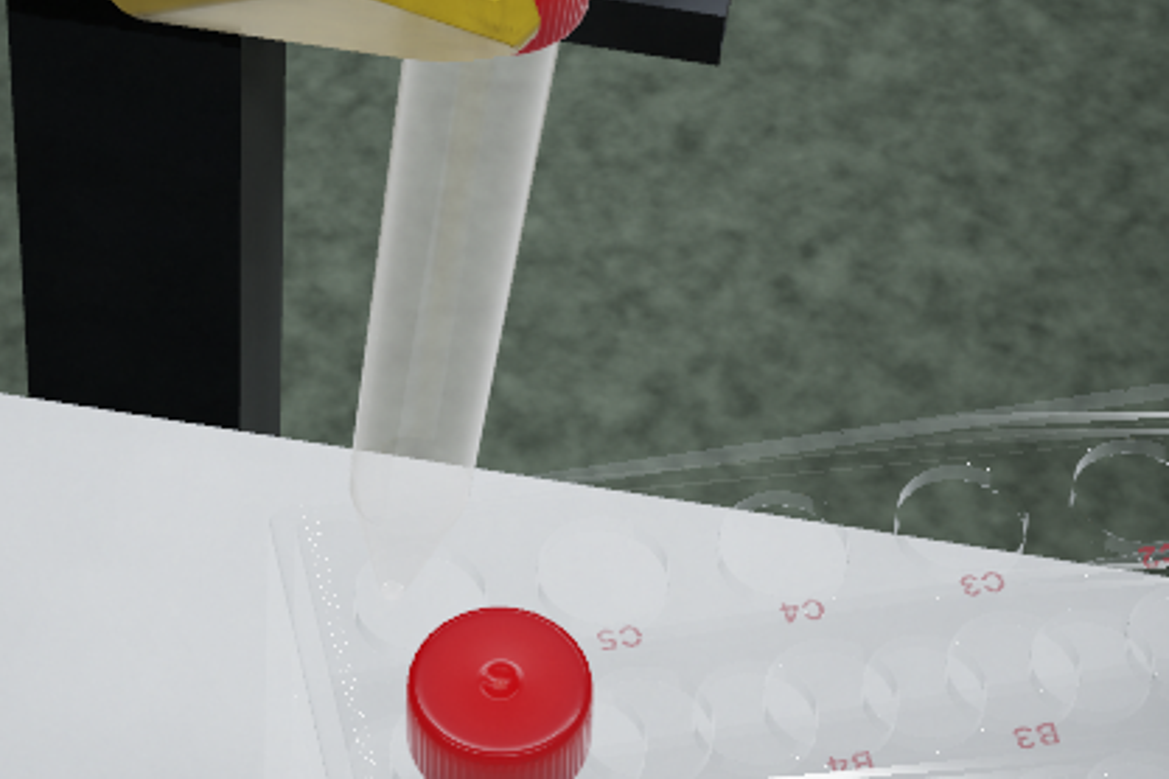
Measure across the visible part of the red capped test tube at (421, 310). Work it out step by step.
Actual span ≈ 1.5 cm
Edges: (373, 301), (501, 326)
Apparent span = √((501 - 373)² + (326 - 301)²) = 130 px
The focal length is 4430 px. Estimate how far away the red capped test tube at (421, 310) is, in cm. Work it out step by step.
Depth = focal length · actual span / apparent span = 4430 · 1.5 / 130 = 51.1 cm
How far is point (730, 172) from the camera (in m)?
1.51
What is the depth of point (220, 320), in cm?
83.2
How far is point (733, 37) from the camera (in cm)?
154.6
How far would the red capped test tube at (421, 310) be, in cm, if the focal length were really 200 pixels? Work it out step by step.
Depth = focal length · actual span / apparent span = 200 · 1.5 / 130 = 2.3 cm
